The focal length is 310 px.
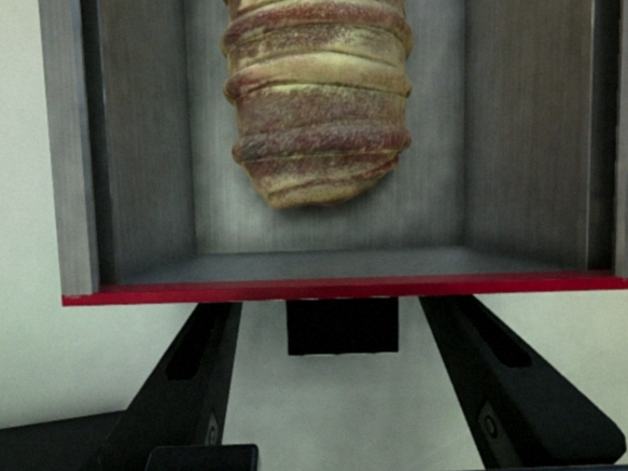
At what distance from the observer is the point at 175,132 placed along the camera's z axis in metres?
0.117

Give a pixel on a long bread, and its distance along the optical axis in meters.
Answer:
[323, 115], 0.102 meters

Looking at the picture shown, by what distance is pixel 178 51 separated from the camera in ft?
0.400

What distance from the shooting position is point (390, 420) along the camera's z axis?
0.490 ft

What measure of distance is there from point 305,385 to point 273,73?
131mm

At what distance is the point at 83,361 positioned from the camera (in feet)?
0.468

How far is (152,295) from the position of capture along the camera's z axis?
6.9 centimetres

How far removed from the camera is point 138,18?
0.301 feet

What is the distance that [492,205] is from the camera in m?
0.119

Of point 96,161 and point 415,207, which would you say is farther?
point 415,207

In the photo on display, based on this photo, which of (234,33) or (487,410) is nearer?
(487,410)

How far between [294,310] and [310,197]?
4.0 centimetres

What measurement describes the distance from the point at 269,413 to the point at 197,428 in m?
0.095

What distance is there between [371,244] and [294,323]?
5.6 cm

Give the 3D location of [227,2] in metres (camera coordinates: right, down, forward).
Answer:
(-0.031, -0.082, 0.110)

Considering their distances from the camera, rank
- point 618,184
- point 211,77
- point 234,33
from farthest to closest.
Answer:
point 211,77, point 234,33, point 618,184

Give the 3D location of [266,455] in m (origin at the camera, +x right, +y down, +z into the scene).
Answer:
(-0.023, 0.104, 0.149)

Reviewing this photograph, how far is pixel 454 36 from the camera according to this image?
13.5cm
